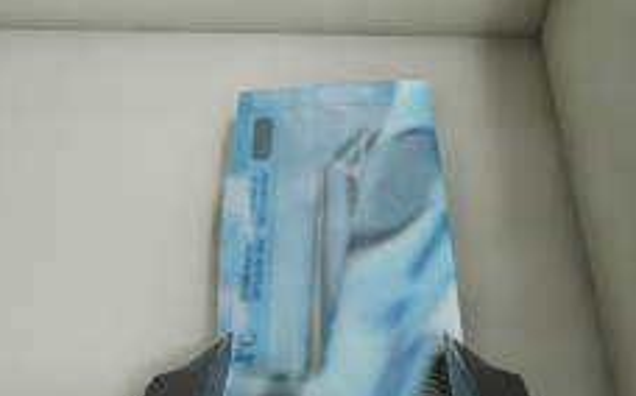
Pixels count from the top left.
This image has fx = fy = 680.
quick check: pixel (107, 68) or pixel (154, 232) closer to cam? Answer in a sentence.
It's pixel (154, 232).
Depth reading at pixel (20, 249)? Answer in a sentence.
Its depth is about 234 mm.
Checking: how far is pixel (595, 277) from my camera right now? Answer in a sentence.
That's 214 mm.
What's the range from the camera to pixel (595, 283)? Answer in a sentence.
Pixel (595, 283) sits about 214 mm away.
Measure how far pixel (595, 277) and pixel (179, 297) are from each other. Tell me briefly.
Roughly 134 mm.
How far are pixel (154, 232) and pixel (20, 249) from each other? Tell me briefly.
Straight line: 45 mm.
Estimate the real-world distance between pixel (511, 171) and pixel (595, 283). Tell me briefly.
roughly 52 mm
